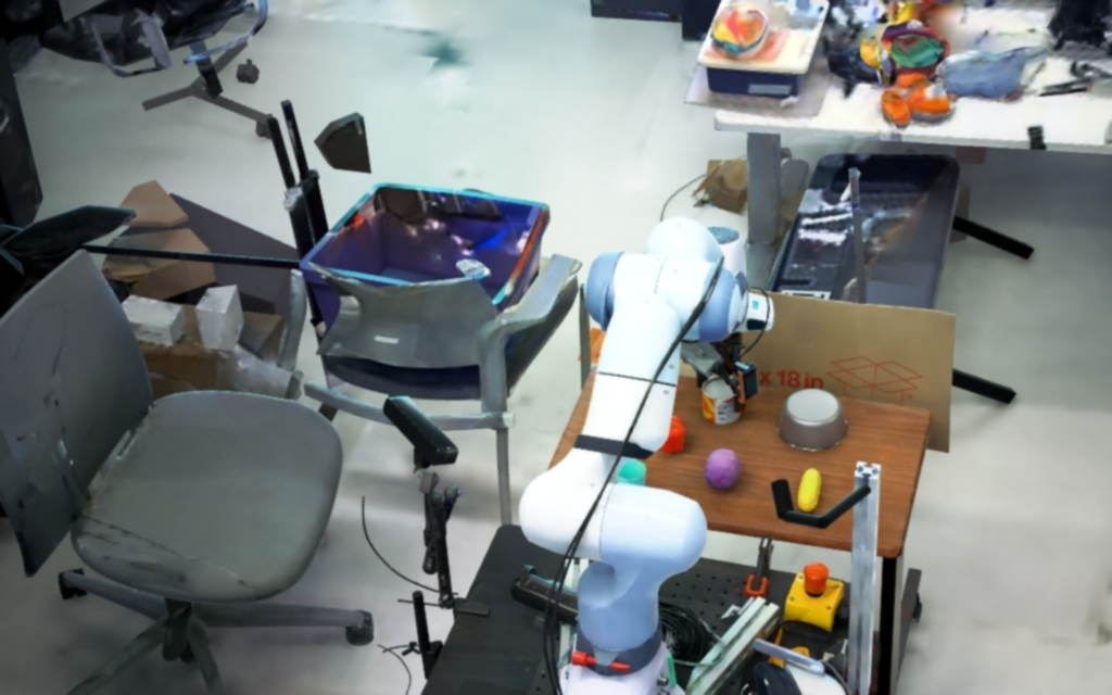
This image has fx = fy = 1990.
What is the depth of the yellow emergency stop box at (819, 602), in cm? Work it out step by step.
Actual span ≈ 11.0 cm
Edges: (811, 636), (828, 569)
Apparent span = √((828 - 811)² + (636 - 569)²) = 69 px
Distance from the camera = focal length · actual span / apparent span = 1990 · 11.0 / 69 = 317.2 cm
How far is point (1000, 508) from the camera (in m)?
4.25
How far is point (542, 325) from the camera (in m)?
4.06
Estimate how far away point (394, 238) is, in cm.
421.7
